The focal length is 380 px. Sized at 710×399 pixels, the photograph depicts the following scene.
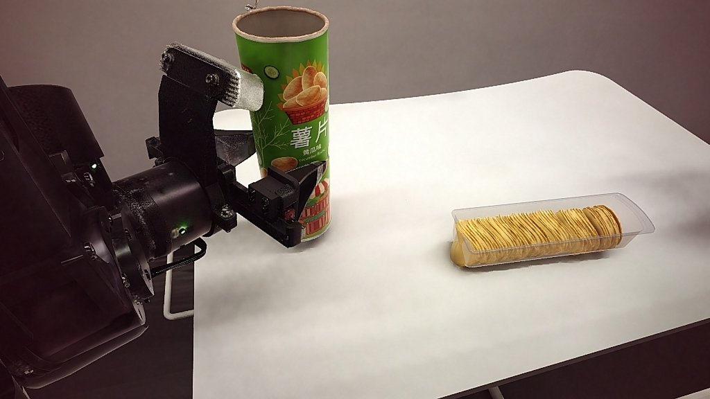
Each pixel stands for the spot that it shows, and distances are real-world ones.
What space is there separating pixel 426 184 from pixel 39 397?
41.41 inches

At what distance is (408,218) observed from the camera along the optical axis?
1.448 ft

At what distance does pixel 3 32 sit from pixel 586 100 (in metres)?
1.069

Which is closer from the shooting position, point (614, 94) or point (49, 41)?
point (614, 94)

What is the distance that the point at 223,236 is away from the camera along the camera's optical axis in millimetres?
415

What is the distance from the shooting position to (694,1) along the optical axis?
1032 mm

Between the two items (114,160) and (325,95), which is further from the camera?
(114,160)

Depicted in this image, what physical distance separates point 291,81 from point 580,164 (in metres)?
0.434

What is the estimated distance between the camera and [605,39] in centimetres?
105.0

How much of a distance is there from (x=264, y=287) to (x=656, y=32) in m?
1.295

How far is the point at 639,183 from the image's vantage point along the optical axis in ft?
1.629

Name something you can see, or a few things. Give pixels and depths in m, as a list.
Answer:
- stacked crisps [469,226]: 0.377 m

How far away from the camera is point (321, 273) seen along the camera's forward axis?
1.264 ft

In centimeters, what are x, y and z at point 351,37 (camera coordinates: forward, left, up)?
(88.3, 0.7, 37.6)

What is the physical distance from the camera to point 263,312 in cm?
35.3

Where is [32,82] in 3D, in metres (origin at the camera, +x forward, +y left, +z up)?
(0.793, 0.669, 0.244)

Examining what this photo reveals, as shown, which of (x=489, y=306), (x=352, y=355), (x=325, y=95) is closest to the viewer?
(x=325, y=95)

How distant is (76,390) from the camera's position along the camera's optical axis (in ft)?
2.995
